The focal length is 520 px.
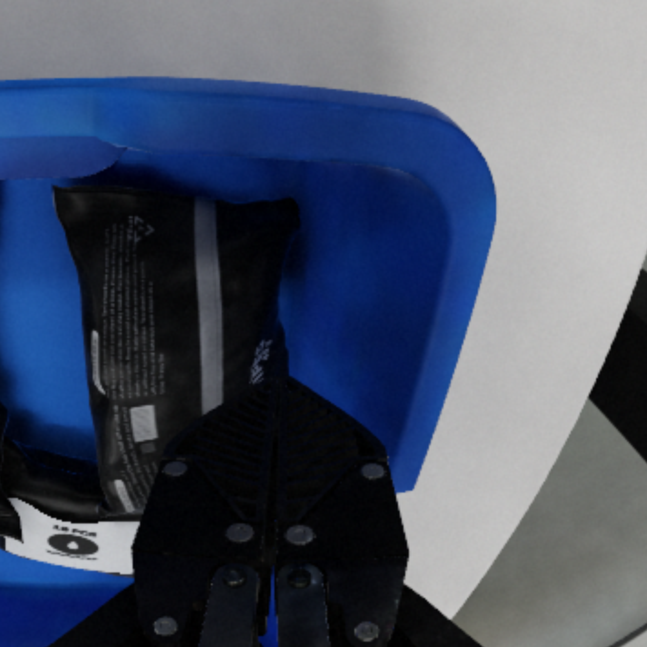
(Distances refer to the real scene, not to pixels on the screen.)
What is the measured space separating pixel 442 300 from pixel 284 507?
5.7 centimetres

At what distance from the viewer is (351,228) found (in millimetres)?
144

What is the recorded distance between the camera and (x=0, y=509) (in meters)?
0.169

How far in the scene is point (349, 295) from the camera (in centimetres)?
15.3

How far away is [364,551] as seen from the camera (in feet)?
0.289

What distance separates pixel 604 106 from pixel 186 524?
0.224m

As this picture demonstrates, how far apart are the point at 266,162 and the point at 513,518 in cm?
34.6

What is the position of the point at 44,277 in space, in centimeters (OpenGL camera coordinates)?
(-9.7, 1.4, -16.4)

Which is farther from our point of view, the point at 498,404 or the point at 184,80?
the point at 498,404

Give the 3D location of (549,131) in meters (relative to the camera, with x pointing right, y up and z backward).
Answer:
(0.095, 0.077, -0.193)

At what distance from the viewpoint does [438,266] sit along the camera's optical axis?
11.6 centimetres

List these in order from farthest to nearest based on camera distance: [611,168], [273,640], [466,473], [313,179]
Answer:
[466,473] → [273,640] → [611,168] → [313,179]

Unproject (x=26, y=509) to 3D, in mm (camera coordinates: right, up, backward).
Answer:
(-119, -80, -182)

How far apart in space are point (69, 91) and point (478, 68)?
0.480 feet

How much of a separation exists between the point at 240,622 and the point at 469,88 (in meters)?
0.179

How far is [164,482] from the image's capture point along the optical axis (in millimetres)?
103

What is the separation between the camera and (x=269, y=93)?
84mm

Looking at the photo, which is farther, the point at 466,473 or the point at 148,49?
the point at 466,473

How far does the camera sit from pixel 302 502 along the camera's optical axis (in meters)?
0.101

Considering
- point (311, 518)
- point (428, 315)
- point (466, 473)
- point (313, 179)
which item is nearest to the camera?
point (311, 518)

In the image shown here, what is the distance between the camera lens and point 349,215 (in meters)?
0.144

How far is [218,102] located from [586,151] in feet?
0.616

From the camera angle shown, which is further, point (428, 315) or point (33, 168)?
point (428, 315)
